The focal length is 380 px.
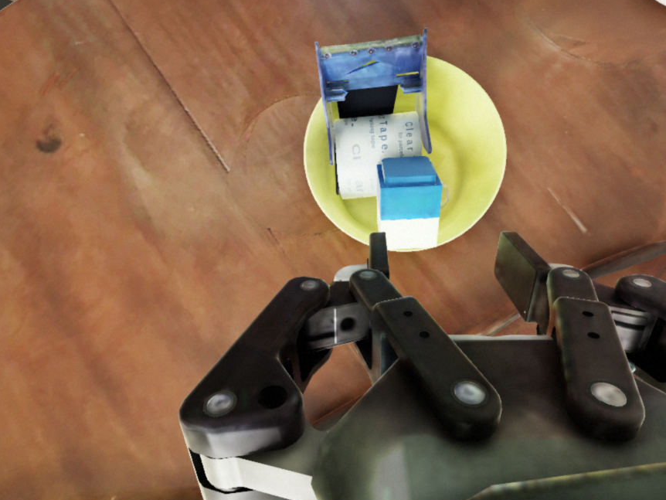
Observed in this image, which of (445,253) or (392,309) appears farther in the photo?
(445,253)

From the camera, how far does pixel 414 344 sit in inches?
3.27

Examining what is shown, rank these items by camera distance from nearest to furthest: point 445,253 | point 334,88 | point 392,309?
point 392,309
point 334,88
point 445,253

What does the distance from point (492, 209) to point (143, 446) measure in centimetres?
29.2

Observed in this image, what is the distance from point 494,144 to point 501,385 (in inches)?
7.33

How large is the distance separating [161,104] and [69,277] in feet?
0.465

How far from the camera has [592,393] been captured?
68 mm

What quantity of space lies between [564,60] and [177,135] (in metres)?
0.289

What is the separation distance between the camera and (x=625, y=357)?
0.076 metres

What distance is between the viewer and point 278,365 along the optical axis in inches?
3.40

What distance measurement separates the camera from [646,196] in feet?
0.834

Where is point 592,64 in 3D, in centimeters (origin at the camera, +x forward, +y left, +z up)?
(26.7, -18.8, 13.4)

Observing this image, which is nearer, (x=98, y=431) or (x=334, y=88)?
(x=334, y=88)

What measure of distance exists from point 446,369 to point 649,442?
0.037 m

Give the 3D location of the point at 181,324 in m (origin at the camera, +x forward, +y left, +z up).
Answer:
(0.277, 0.106, -0.052)

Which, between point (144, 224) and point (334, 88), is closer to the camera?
point (334, 88)

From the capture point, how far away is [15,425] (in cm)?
28.1

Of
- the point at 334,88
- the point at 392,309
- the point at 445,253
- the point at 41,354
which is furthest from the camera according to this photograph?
the point at 41,354

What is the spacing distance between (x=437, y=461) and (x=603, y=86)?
30.8 cm

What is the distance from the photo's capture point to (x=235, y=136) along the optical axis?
0.942ft

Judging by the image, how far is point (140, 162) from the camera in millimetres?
292

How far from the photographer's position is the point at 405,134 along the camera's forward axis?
0.710 feet

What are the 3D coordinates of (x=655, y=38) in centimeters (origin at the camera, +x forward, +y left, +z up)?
(26.5, -23.4, 15.4)
